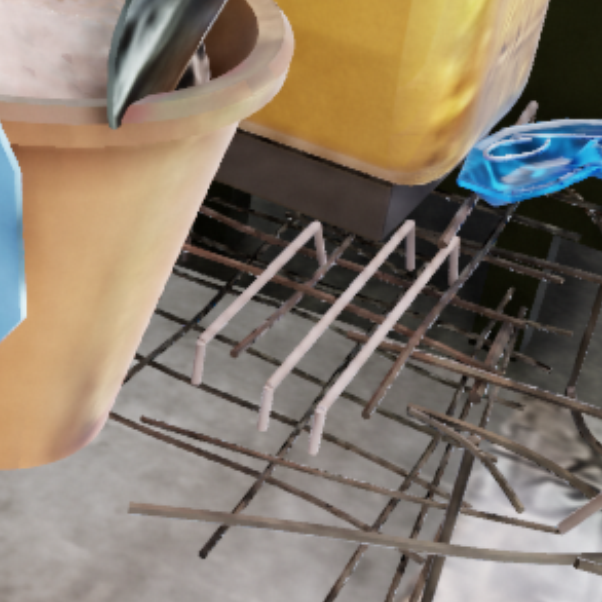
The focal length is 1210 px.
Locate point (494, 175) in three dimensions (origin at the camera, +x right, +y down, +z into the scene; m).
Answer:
(0.108, -0.071, 0.682)

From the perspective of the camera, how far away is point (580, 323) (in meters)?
1.039

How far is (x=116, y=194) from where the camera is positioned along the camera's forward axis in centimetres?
38.2

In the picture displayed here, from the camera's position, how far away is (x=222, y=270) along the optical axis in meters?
1.019

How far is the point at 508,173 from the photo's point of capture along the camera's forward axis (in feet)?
2.270

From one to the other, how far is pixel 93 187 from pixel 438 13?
0.831 ft

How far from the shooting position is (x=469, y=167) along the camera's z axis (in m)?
0.660

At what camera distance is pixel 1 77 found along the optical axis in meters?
0.363

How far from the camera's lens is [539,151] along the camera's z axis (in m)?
0.692

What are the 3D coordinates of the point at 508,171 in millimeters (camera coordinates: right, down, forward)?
(118, -74, 692)

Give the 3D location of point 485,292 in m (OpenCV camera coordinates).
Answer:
(0.144, -0.007, 0.956)

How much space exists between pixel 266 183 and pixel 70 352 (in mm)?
277

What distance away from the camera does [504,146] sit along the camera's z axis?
0.696 metres

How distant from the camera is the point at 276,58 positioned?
1.308ft
